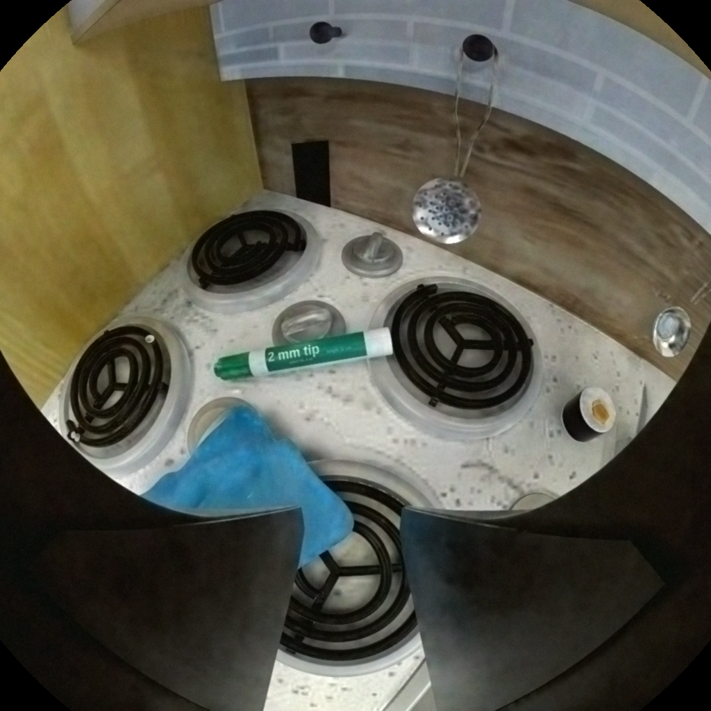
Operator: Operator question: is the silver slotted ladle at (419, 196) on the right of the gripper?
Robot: yes
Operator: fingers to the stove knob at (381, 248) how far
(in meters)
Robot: 0.220 m
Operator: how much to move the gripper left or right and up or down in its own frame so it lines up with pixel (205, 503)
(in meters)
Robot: left 0.088 m, then down 0.052 m
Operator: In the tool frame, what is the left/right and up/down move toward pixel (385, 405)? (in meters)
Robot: right 0.020 m, then down 0.010 m
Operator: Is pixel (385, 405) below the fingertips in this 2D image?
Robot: no
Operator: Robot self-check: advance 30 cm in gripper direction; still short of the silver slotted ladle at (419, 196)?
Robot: no
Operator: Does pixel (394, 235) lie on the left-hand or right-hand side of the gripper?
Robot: right
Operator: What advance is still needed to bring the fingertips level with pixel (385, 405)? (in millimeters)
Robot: 105 mm
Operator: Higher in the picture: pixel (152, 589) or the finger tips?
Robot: the finger tips
